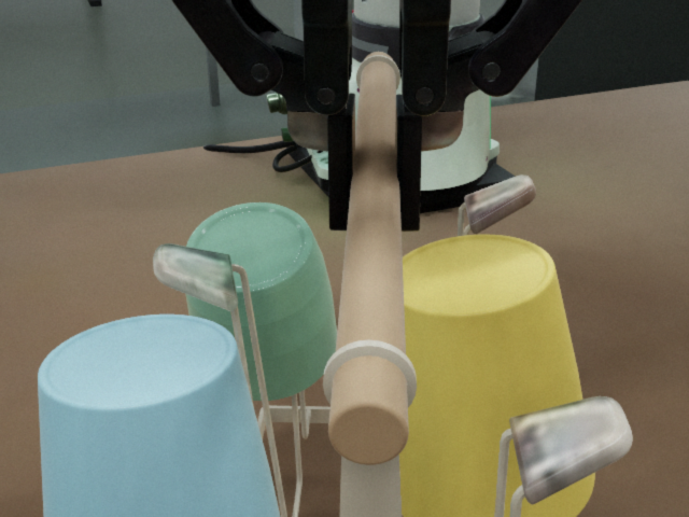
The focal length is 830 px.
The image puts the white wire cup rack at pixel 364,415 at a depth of 15 cm.
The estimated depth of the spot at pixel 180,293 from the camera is 63 cm.
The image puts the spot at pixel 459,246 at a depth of 28 cm.
